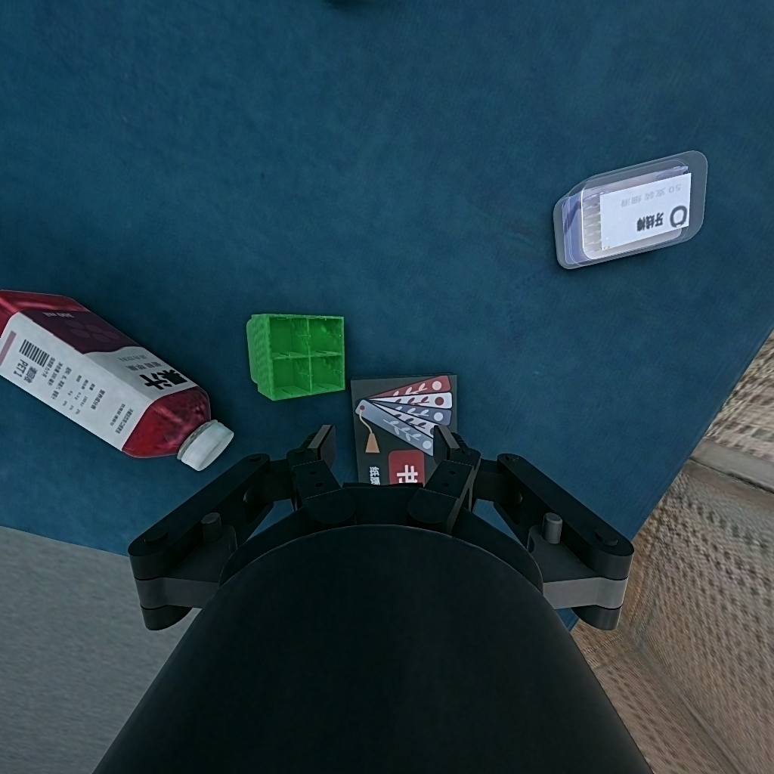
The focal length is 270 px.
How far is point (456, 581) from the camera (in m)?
0.037
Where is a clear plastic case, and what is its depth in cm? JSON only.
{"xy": [618, 215], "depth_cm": 19.9}
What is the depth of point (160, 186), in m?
0.225
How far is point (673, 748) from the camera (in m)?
0.375
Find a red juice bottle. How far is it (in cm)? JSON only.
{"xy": [65, 332], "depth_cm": 20.1}
